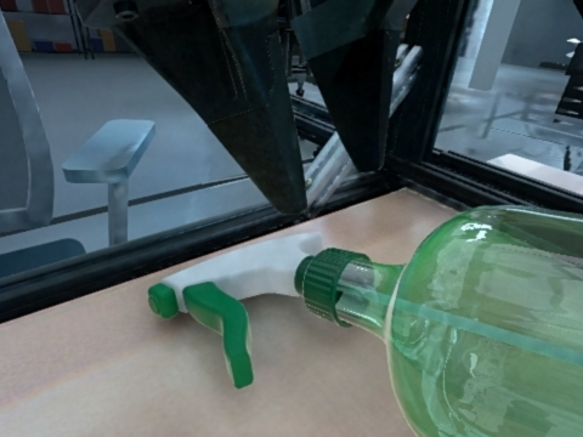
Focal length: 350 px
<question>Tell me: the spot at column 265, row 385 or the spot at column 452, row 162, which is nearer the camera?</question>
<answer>spot at column 265, row 385</answer>
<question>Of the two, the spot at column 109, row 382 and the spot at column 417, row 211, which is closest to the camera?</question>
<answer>spot at column 109, row 382</answer>
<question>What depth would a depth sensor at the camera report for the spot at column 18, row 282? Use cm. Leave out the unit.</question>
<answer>17.9</answer>
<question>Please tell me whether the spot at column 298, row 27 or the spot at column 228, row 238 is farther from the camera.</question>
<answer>spot at column 228, row 238</answer>
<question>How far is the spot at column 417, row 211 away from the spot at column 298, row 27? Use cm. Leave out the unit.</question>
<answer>16.4</answer>
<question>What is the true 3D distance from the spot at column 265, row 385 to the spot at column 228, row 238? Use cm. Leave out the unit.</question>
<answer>12.2</answer>
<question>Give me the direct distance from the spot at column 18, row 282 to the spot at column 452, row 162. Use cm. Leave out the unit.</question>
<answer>32.6</answer>
